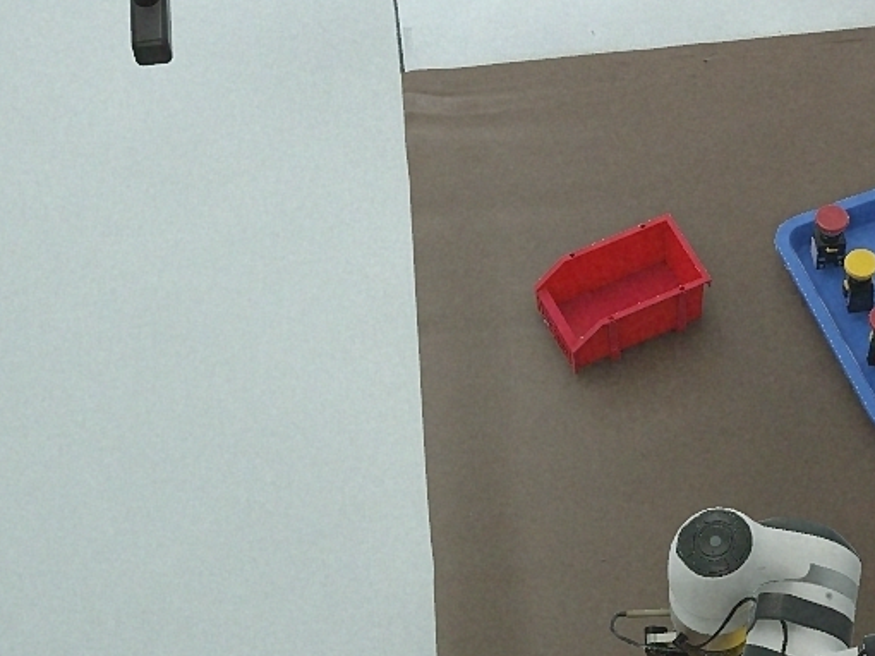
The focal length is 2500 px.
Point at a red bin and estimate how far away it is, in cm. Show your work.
Location: (594, 309)
Endpoints: (547, 325), (699, 261)
Apparent size = √((699 − 547)² + (325 − 261)²) = 165 px
Physical size ≈ 19.8 cm
Depth = focal length × physical size ÷ apparent size = 2500 × 19.8 ÷ 165 = 300.0 cm
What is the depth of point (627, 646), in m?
2.735
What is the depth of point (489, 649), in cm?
273.2
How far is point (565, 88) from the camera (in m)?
3.144
